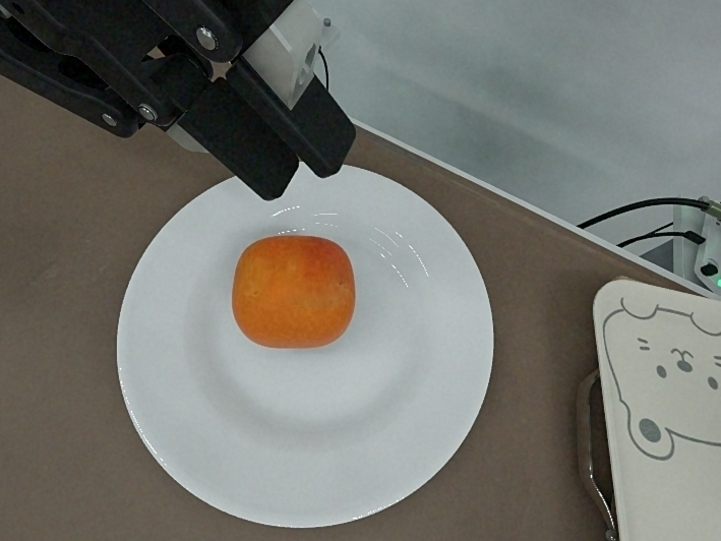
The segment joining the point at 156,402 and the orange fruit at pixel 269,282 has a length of 9 centimetres.
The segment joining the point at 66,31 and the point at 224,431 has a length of 18 centimetres.
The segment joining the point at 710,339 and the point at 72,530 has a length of 42 centimetres.
